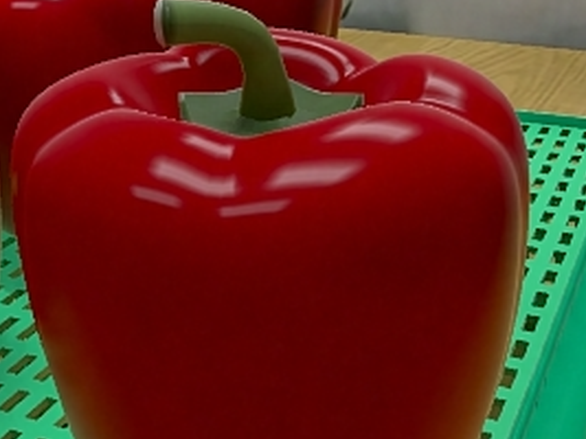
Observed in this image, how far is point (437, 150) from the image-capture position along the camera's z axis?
112mm

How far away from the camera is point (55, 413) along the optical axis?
19.6 centimetres

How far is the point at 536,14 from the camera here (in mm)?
796

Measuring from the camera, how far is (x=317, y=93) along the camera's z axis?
0.142 m

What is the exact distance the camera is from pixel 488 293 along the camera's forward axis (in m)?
0.119

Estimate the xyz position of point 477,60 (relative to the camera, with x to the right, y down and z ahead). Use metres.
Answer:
(0.149, -0.128, 0.777)

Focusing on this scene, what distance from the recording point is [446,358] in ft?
0.387

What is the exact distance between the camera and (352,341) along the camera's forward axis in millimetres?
109

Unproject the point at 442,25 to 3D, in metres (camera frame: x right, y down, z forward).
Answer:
(0.130, -0.170, 0.842)

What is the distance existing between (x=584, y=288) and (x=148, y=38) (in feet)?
0.403

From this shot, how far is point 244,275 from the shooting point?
10.6 centimetres

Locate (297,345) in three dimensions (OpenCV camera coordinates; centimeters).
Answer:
(0.0, 1.4, 10.8)

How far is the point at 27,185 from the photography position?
0.403 ft
